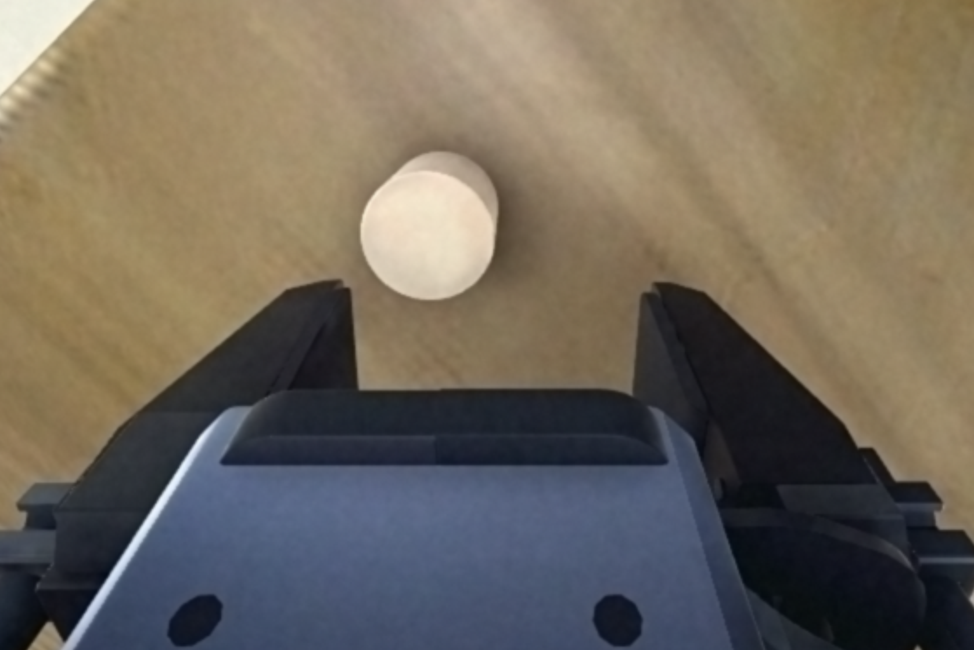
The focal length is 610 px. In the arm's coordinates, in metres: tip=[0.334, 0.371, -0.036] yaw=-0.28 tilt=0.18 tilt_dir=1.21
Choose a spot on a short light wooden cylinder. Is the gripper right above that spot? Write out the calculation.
Short light wooden cylinder: at (427, 243)
Going straight down, the gripper lands at: (503, 234)
Error right in the image ≈ -0.016 m
Error up in the image ≈ 0.006 m
Image right, in the arm's axes = (cos(yaw), sin(yaw)) = (cos(-0.28), sin(-0.28)) = (0.961, -0.276)
Image up, in the arm's axes = (-sin(yaw), cos(yaw)) = (0.276, 0.961)
Move = error right * image right + error up * image up = -0.016 * (0.961, -0.276) + 0.006 * (0.276, 0.961) = (-0.014, 0.010) m
Target = tip + move = (0.334, 0.371) + (-0.014, 0.010) = (0.320, 0.381) m
Length of the move = sqrt((-0.014)^2 + 0.010^2) = 0.017 m
Lined up (within 0.02 m)? 0.017 < 0.02, so yes
